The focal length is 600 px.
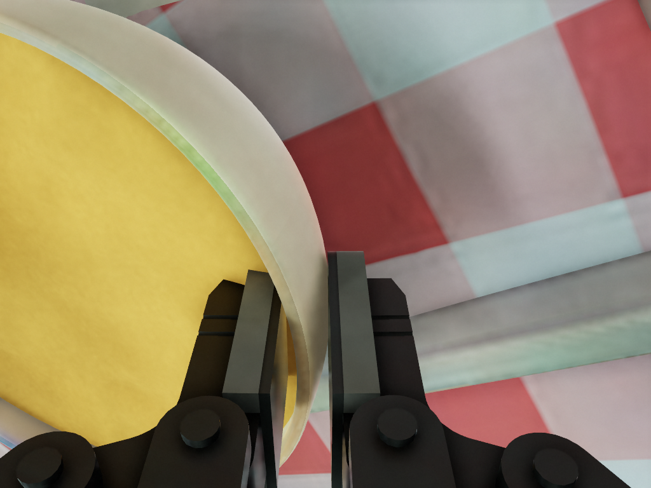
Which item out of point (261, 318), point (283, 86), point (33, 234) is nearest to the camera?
point (261, 318)

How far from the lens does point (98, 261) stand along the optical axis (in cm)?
11.7

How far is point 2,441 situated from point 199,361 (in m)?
0.092

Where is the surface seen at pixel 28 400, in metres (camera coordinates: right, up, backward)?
(-0.077, -0.041, -0.156)

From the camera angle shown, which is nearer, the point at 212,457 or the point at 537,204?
the point at 212,457

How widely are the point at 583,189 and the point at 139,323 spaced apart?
99mm

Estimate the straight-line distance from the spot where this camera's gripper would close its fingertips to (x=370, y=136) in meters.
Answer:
0.050

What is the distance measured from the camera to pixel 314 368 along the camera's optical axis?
0.343 ft

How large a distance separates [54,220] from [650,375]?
0.142 meters

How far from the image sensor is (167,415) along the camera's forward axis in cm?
7.9

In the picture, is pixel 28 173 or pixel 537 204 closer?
pixel 28 173

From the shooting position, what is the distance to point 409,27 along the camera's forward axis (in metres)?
0.126

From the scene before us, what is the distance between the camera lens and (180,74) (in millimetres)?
94

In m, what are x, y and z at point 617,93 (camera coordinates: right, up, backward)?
(0.057, 0.029, -0.117)

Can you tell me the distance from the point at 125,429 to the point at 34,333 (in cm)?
3.2

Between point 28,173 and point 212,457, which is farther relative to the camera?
point 28,173

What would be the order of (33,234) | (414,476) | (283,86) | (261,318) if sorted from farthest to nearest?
1. (283,86)
2. (33,234)
3. (261,318)
4. (414,476)

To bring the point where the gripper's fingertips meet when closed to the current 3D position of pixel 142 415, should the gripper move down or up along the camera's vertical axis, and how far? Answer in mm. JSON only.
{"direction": "down", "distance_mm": 28}

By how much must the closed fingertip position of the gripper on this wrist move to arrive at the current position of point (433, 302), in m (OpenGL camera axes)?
(0.033, -0.003, -0.049)

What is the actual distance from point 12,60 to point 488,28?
0.087m

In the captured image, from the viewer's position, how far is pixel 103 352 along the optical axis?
135 mm

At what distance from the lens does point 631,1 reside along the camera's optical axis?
108mm

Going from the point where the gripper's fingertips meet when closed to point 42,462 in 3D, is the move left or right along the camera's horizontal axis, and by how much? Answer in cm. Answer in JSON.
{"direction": "left", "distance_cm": 3.0}

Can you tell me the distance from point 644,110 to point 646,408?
8.2cm

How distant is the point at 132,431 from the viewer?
0.482 ft

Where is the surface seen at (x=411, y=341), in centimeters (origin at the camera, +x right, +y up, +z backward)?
(1.4, -1.6, -9.7)

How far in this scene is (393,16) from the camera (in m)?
0.126
